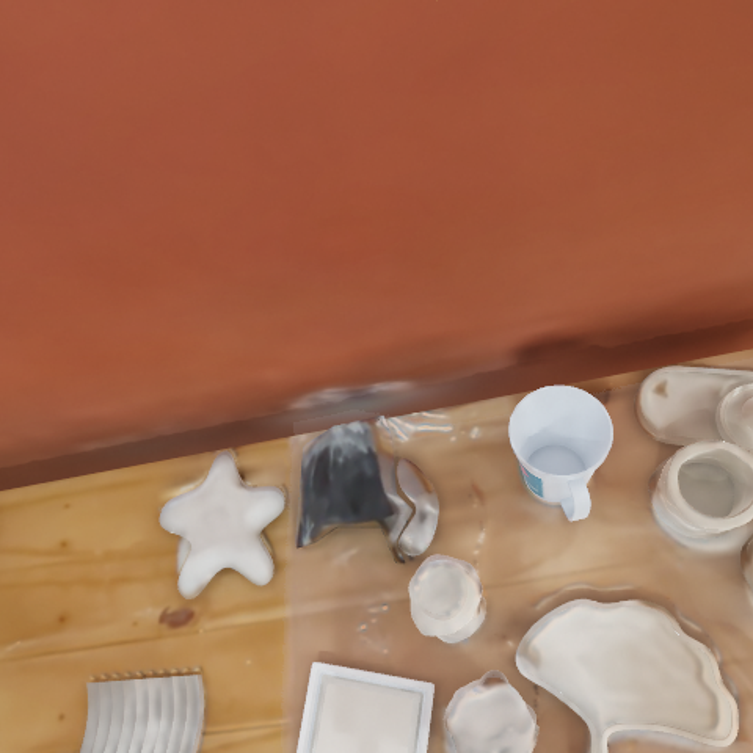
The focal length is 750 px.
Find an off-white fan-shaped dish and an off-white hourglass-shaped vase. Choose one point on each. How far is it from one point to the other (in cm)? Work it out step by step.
Off-white fan-shaped dish: pixel (654, 676), depth ≈ 63.4 cm
Off-white hourglass-shaped vase: pixel (457, 604), depth ≈ 59.8 cm
Gap in the image plane ≈ 18.6 cm
Depth gap = 63.4 - 59.8 = 3.6 cm
Total distance = √(gap in the image plane² + depth gap²) = √(18.6² + 3.6²) = 18.9 cm
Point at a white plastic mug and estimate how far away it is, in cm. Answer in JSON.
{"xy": [563, 444], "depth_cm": 73.3}
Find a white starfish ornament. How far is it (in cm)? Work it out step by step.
Position in the image: (229, 516)
Edge pixels: (171, 531), (282, 510)
Apparent span = √((282 - 171)² + (531 - 510)²) = 113 px
Physical span ≈ 11.9 cm
Distance = focal length · physical span / apparent span = 750 · 11.9 / 113 = 79.0 cm
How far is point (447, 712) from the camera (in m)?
0.63
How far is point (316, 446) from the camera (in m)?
0.79
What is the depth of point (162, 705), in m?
0.72
